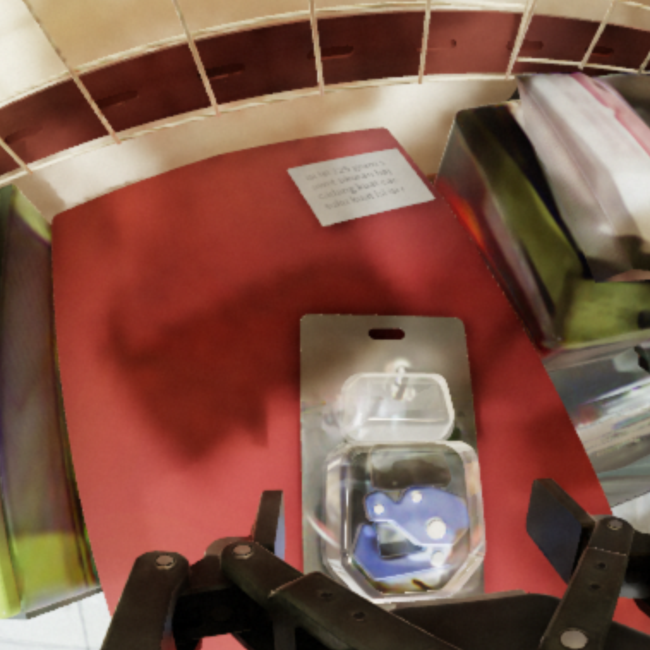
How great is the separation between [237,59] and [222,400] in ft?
0.50

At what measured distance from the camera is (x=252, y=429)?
20.0 centimetres

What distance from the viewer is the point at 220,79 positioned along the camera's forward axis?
191mm

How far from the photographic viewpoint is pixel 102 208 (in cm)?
24.4

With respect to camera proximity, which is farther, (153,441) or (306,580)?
(153,441)

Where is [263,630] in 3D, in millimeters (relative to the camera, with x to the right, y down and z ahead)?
(-16, 76, 100)

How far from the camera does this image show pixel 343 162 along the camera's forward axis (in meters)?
0.25

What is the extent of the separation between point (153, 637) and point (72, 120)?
0.21 m

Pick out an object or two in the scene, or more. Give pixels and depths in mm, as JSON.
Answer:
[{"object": "wire rack", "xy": [527, 18], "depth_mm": 173}]

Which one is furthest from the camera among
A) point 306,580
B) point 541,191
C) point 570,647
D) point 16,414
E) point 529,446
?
point 541,191

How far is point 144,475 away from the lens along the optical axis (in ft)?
0.62

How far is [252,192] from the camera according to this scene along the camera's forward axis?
0.811 feet

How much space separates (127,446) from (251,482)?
59 millimetres

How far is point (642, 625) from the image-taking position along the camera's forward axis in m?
0.16

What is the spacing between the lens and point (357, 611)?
75mm

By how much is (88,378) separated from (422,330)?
0.16 m

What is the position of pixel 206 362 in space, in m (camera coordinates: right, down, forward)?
(-0.054, 0.017, 0.211)
